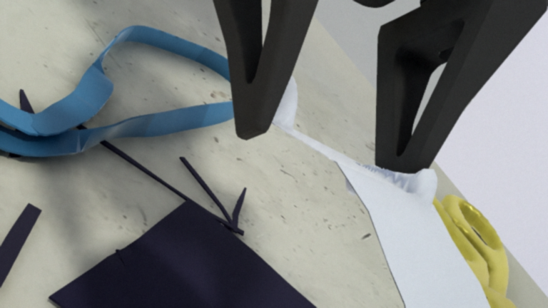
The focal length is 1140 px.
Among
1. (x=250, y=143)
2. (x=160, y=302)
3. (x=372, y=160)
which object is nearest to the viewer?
(x=160, y=302)

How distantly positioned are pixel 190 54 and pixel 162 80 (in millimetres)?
48

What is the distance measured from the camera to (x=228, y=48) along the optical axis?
0.344 m

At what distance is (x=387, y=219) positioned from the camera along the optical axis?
0.975 ft

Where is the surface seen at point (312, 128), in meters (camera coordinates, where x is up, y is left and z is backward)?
(0.015, -0.023, -0.673)

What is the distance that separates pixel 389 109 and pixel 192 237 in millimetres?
149

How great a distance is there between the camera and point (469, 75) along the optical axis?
1.129 ft

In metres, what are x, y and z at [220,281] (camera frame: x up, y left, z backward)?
(-0.053, 0.022, -0.474)

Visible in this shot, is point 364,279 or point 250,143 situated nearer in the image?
point 364,279

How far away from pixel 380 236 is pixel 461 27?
100 millimetres

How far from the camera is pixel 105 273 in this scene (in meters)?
0.432

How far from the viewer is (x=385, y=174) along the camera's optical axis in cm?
33.8

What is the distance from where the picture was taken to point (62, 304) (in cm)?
40.3

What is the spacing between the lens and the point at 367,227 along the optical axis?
605mm

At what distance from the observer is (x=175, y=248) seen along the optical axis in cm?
47.5

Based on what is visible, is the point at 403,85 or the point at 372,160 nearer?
the point at 403,85

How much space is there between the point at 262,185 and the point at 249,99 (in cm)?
25.0
